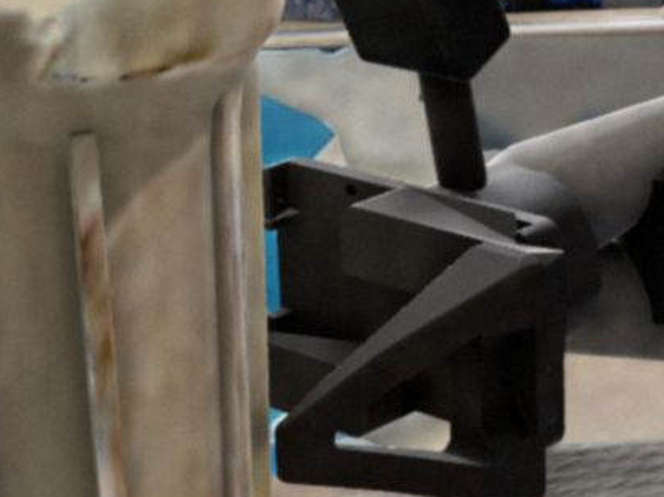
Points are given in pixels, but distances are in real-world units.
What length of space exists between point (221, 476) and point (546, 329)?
95 millimetres

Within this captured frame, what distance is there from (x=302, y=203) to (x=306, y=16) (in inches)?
20.65

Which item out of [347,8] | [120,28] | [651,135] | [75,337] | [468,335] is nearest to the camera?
[120,28]

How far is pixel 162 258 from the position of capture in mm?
535

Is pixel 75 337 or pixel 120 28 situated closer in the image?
pixel 120 28

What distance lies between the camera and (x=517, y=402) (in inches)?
24.16

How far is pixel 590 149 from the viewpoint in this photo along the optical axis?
0.690m

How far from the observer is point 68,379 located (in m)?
0.536

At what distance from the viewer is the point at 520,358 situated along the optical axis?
0.607m

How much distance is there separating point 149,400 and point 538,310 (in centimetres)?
11.0

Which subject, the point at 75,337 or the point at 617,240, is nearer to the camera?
the point at 75,337

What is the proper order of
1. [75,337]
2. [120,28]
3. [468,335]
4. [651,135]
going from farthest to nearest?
[651,135] > [468,335] > [75,337] > [120,28]

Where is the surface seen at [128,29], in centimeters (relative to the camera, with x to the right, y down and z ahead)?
(-4.2, -4.5, 50.0)

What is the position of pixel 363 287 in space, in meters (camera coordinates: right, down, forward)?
(0.009, 0.011, 0.680)

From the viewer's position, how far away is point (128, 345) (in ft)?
1.760

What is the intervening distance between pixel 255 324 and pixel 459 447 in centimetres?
6.8

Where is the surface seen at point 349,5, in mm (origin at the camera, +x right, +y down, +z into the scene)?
(5, -65, 646)

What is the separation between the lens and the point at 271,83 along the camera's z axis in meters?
1.159

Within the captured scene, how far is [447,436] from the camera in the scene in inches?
42.74

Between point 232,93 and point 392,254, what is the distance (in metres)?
0.113

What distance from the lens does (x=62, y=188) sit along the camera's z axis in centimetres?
52.0

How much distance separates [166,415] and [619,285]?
198 millimetres

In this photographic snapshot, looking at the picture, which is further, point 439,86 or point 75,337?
point 439,86
